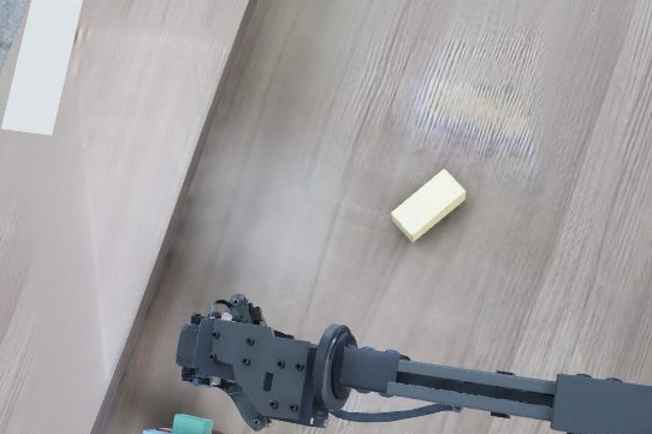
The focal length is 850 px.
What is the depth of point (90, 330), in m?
0.702
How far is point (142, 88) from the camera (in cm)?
72.5
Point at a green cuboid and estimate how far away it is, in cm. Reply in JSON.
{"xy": [184, 426], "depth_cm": 74.1}
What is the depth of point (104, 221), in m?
0.715
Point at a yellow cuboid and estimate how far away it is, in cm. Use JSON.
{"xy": [419, 204], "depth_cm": 75.0}
